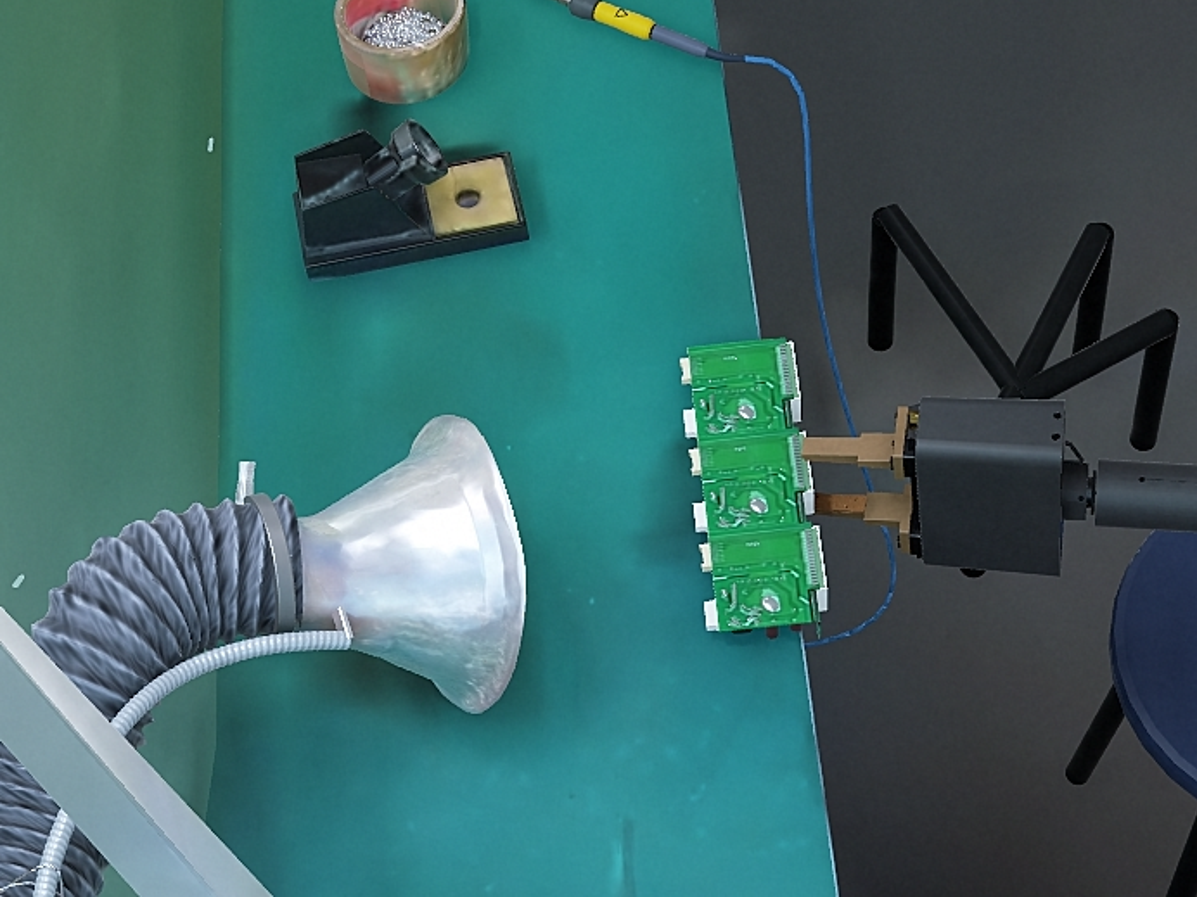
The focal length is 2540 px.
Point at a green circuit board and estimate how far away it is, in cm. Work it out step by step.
Pixel: (789, 571)
Endpoints: (704, 497), (813, 485)
Span in the image = √((813 − 704)² + (497 − 485)²) = 110 px
Physical span ≈ 6.9 cm
Depth = focal length × physical span / span in the image = 2540 × 6.9 / 110 = 159.3 cm
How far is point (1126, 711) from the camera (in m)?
1.845
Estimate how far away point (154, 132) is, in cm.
181.5
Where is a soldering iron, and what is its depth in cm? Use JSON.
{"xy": [633, 25], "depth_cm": 181.3}
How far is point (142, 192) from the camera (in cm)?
178.4
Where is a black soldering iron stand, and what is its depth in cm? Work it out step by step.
Pixel: (353, 196)
Endpoints: (295, 213), (514, 171)
Span in the image = √((514 − 295)² + (213 − 171)²) = 223 px
Physical span ≈ 15.3 cm
Depth = focal length × physical span / span in the image = 2540 × 15.3 / 223 = 174.3 cm
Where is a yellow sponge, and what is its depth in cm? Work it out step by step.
Pixel: (492, 180)
Endpoints: (429, 206), (510, 189)
Span in the image = √((510 − 429)² + (206 − 189)²) = 83 px
Physical span ≈ 5.6 cm
Depth = focal length × physical span / span in the image = 2540 × 5.6 / 83 = 171.4 cm
